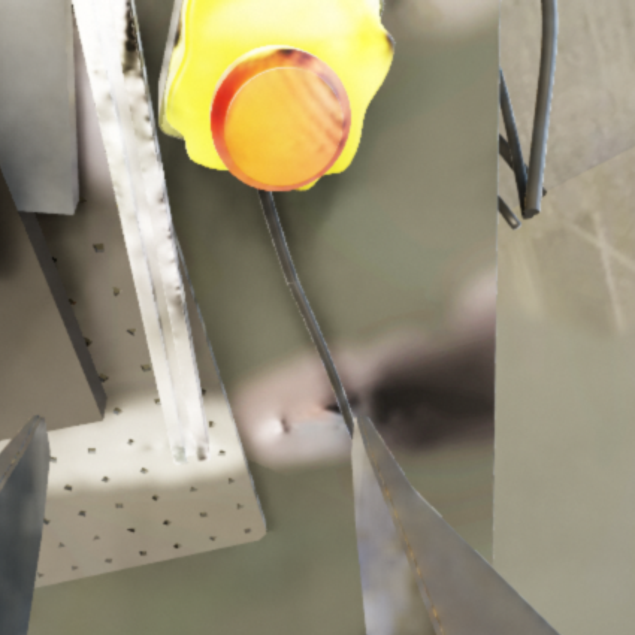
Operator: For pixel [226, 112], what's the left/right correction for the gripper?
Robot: Right 0.6 centimetres
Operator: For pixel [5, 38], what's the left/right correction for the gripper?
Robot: Left 8.1 centimetres
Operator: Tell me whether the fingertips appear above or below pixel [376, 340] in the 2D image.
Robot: Below
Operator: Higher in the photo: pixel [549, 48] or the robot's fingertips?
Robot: Pixel [549, 48]
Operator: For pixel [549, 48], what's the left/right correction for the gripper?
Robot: Right 16.1 centimetres
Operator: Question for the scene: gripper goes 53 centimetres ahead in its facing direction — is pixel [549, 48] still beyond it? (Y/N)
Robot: N
